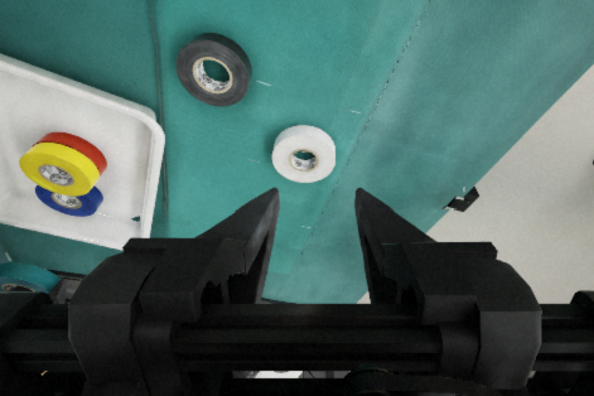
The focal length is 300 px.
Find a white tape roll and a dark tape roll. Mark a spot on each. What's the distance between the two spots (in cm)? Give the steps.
White tape roll: pixel (323, 167), depth: about 36.4 cm
Dark tape roll: pixel (237, 77), depth: about 28.4 cm
Gap in the image plane: about 11.8 cm
Depth gap = 36.4 - 28.4 = 8.0 cm
Total distance = sqrt(gap in the image plane^2 + depth gap^2) = sqrt(11.8^2 + 8.0^2) = 14.3 cm
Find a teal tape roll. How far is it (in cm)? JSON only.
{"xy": [38, 279], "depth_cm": 36.3}
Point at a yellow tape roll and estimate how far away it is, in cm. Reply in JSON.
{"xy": [81, 168], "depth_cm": 35.8}
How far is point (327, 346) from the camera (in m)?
0.063
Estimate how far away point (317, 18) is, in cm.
26.7
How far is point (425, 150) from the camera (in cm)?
39.6
